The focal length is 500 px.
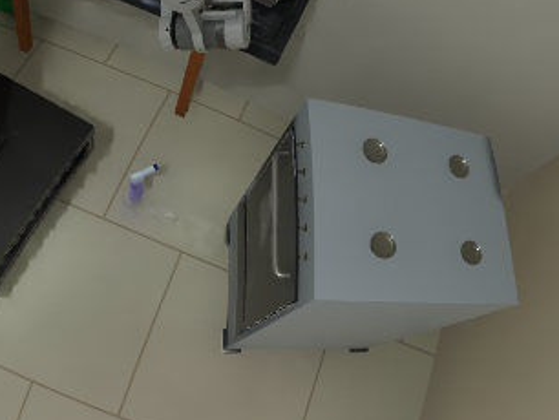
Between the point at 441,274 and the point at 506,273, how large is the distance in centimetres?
21.8

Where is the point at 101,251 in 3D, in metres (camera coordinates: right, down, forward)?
(-0.626, 0.135, 1.680)

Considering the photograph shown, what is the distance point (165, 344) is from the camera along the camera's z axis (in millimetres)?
1630

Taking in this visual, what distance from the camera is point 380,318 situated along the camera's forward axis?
120.1 centimetres

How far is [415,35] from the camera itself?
1546 mm

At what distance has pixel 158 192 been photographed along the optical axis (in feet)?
6.010

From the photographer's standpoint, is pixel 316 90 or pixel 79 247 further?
pixel 316 90

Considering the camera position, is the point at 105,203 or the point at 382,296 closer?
the point at 382,296

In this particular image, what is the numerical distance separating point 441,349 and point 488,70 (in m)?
1.117

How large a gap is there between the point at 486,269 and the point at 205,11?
2.839ft

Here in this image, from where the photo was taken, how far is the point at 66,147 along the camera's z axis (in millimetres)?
1351

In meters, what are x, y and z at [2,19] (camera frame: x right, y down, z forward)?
(-1.220, -0.885, 1.900)

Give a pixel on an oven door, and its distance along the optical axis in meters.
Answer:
[274, 254], 1.113 meters

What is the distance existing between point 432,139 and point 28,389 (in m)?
1.444

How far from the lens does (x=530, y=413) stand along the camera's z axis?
4.215ft

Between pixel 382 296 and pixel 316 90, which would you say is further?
pixel 316 90

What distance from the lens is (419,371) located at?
6.231 feet

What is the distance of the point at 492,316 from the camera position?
1.710 m
